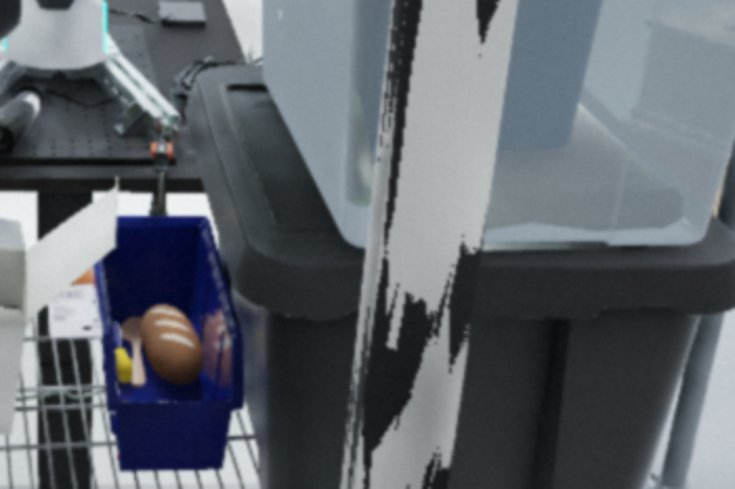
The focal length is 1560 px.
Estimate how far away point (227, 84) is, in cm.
164.5
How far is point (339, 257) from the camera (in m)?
1.26
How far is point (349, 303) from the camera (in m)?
1.25
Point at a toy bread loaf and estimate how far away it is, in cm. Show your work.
Pixel: (175, 355)
Edges: (147, 356), (194, 332)
Apparent size = √((194 − 147)² + (356 − 332)²) = 53 px
True size ≈ 5.6 cm
Depth = focal length × true size / apparent size = 1560 × 5.6 / 53 = 164.8 cm
